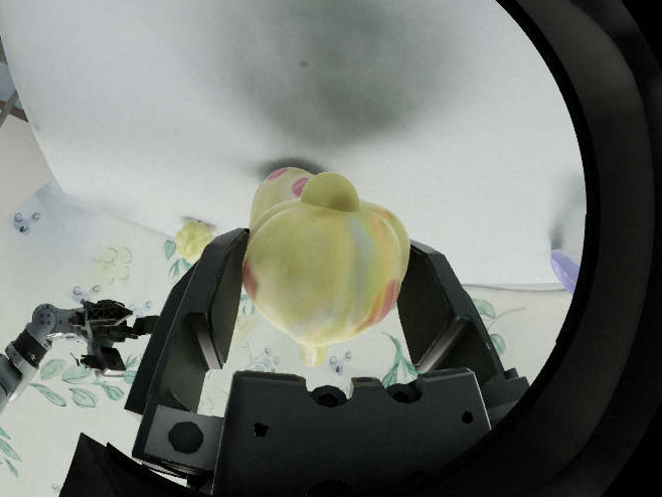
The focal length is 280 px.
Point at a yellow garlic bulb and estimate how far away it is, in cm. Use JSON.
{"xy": [355, 273], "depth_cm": 7.4}
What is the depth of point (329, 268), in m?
0.072
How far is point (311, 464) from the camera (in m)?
0.022
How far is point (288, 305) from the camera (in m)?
0.076
